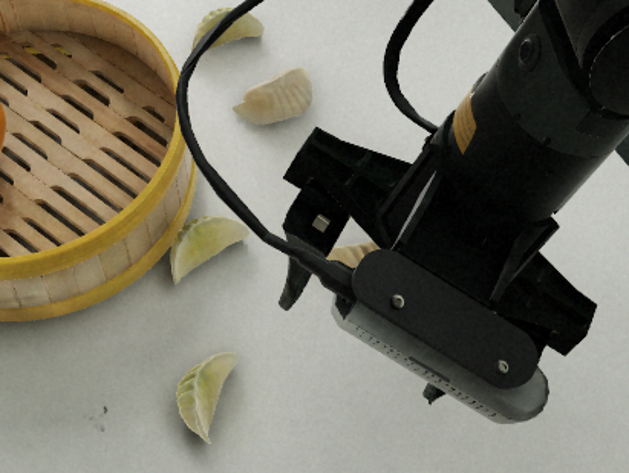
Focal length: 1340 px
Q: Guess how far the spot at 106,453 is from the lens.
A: approximately 784 mm
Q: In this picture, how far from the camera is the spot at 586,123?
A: approximately 468 mm
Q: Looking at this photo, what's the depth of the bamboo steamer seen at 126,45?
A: approximately 907 mm
